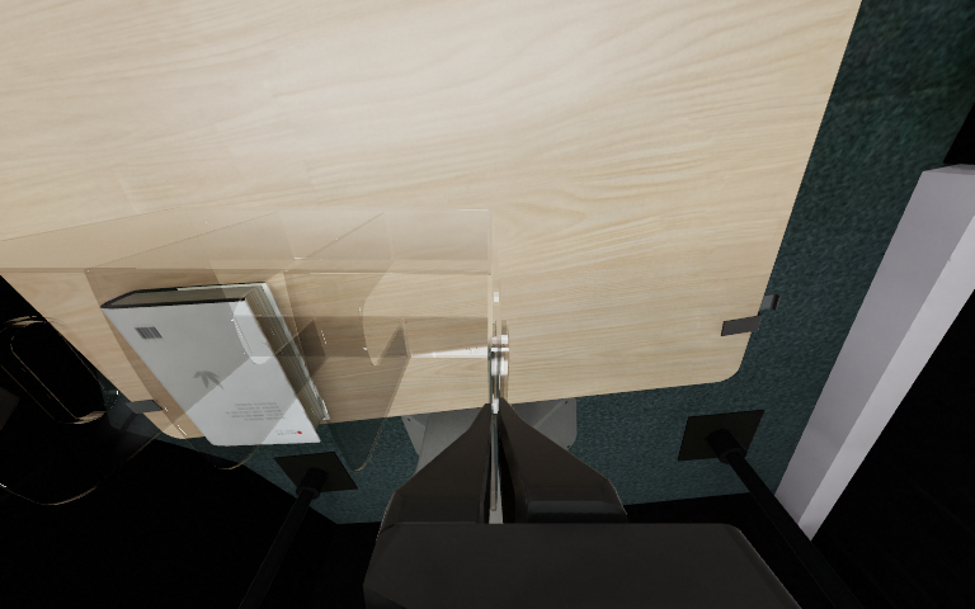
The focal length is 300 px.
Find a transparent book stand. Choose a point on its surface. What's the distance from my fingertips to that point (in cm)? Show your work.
Where the fingertips would meet: pixel (494, 413), depth ≈ 13.7 cm
Transparent book stand: pixel (169, 359), depth ≈ 14.3 cm
Forward = object depth - fingertip depth = 14.3 - 13.7 = 0.6 cm
Right of the fingertips ≈ -15.5 cm
Down from the fingertips ≈ -2.3 cm
Total distance = sqrt(forward^2 + right^2 + down^2) = sqrt(0.6^2 + (-15.5)^2 + (-2.3)^2) = 15.7 cm
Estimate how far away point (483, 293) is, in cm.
32.2
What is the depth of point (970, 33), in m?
0.700
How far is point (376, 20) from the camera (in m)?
0.215
